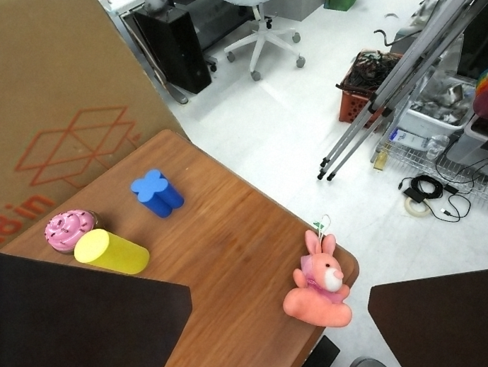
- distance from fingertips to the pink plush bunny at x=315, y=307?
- Around 101 millimeters to the pink plush bunny at x=315, y=307.
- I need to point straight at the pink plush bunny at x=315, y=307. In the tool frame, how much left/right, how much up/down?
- To line the gripper up with the pink plush bunny at x=315, y=307 in its own frame, it should move 32 millimeters right and 68 millimeters down.
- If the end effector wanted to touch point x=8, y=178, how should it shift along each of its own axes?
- Using the gripper's own axes, the move from the fingertips to point x=8, y=178 is 325 millimeters left, 18 millimeters up and 181 millimeters forward.
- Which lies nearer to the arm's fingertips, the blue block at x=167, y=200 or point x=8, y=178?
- The blue block at x=167, y=200 is the nearer one.
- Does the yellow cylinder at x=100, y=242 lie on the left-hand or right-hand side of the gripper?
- That's left.
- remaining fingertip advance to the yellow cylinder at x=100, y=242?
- Roughly 92 millimeters.
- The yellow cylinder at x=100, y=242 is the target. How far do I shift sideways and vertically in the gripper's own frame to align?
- The sideways and vertical offset from the gripper's axis to the yellow cylinder at x=100, y=242 is 151 millimeters left and 23 millimeters down.
